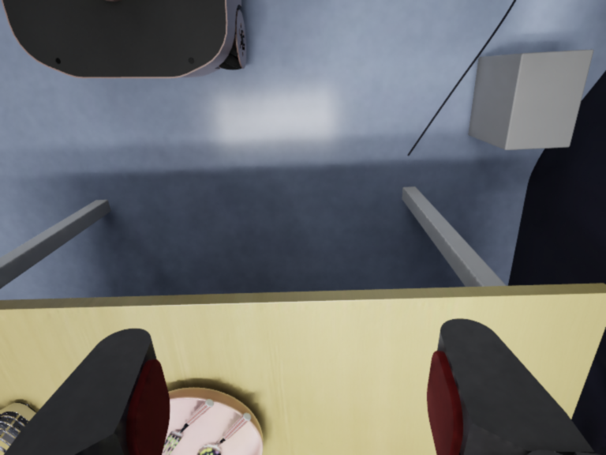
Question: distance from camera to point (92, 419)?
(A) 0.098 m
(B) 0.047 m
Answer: A

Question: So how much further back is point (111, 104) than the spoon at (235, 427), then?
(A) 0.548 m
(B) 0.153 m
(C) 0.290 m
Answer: A

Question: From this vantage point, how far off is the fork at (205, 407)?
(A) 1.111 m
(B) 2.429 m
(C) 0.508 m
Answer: C

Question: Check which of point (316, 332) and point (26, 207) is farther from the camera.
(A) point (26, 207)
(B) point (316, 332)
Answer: A

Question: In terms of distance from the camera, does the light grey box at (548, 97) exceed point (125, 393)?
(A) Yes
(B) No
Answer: A

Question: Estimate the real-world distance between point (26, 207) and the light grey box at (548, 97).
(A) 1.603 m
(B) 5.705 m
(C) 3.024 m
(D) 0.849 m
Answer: A

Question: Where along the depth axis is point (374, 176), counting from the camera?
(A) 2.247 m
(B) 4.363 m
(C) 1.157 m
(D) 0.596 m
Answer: C

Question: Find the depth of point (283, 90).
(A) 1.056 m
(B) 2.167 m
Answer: A

